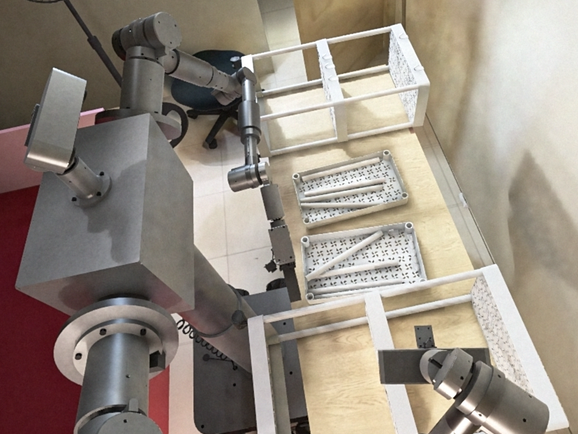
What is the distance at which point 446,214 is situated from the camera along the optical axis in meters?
1.24

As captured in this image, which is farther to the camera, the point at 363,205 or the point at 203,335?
the point at 363,205

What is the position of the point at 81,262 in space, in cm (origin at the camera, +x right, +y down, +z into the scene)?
(-29.2, 6.2, 61.5)

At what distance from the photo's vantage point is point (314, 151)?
57.05 inches

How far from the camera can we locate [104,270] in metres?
0.61

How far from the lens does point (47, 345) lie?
1739mm

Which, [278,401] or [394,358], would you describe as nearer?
[394,358]

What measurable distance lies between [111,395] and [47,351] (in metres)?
1.43

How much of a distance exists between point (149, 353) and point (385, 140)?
1.06 meters

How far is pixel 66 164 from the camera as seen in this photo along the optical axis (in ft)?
1.69

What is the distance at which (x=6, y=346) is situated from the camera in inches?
69.67

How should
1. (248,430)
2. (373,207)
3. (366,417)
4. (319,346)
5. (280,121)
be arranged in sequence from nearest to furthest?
(366,417) → (319,346) → (373,207) → (280,121) → (248,430)

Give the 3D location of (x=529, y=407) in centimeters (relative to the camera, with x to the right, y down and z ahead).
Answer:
(23.2, 18.2, 40.3)

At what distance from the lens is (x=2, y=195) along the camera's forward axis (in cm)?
219.5

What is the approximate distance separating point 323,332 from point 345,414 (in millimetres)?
198

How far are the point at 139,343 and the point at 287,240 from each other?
0.40 meters

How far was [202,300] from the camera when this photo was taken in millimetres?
990
